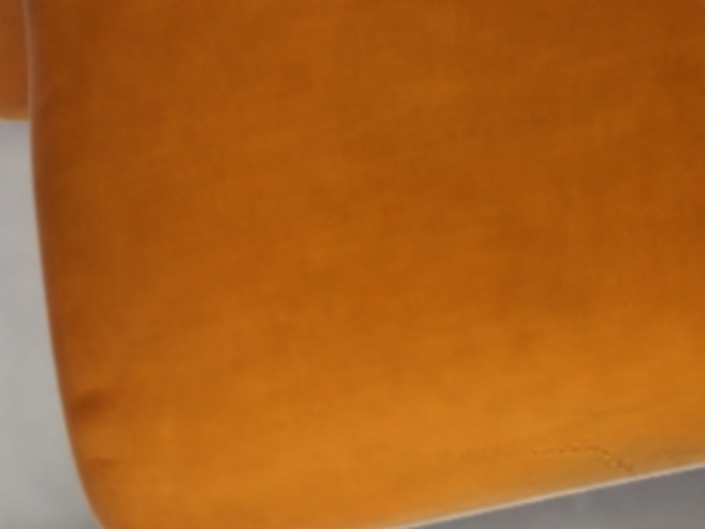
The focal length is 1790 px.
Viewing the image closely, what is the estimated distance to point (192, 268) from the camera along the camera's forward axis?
819 mm

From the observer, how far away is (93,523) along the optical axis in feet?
3.107

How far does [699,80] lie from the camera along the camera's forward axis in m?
0.762

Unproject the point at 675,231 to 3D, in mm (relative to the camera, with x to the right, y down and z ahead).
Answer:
(139, -14, 769)

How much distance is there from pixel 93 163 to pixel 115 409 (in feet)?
0.377

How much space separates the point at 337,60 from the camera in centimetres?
79.3

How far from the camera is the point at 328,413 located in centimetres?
81.3

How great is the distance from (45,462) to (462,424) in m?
0.278

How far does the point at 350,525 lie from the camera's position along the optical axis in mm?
849

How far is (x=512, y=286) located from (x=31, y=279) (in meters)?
0.360

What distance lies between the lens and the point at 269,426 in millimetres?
820

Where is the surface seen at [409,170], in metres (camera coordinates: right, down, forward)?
(0.025, -0.042, 0.789)

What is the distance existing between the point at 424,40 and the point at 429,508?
0.719 feet

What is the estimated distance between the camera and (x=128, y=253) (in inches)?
32.61

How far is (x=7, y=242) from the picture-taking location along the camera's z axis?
41.59 inches

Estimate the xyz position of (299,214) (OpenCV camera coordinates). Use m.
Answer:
(-0.024, -0.023, 0.801)
